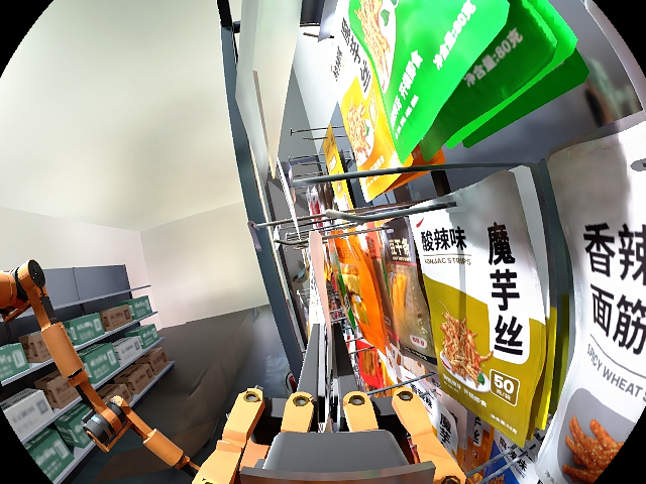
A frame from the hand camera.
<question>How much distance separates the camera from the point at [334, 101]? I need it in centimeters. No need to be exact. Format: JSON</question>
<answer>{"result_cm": 108}</answer>
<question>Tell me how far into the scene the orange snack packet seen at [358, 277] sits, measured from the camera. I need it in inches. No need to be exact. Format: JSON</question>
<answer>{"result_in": 18}</answer>
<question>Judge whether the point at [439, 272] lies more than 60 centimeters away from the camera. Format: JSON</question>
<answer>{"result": false}</answer>
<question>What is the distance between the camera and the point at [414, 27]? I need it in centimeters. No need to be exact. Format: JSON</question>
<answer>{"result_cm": 9}</answer>
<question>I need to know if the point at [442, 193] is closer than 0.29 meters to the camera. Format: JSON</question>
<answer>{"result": false}</answer>
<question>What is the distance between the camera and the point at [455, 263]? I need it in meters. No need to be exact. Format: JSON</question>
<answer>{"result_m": 0.22}</answer>
